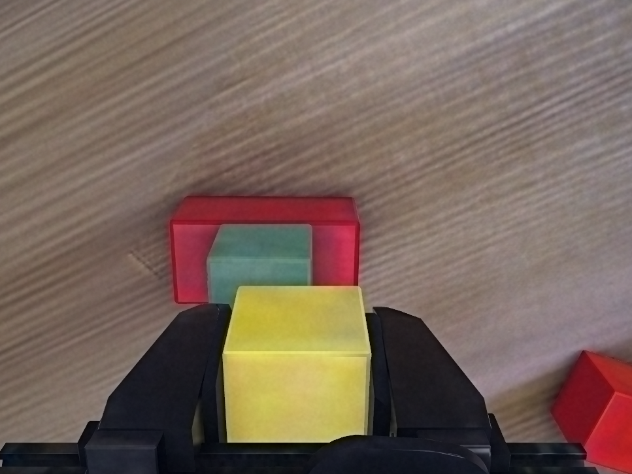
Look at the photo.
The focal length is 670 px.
Input: Quick one: pixel <531, 459> or pixel <227, 153>, which is farther out from the camera?
Output: Pixel <227, 153>
Input: Quick one: pixel <214, 250> or pixel <217, 463>, which is farther out from the camera?
Output: Pixel <214, 250>
Input: How far do you reckon pixel <217, 463> is from pixel <227, 153>?
Output: About 13.8 cm
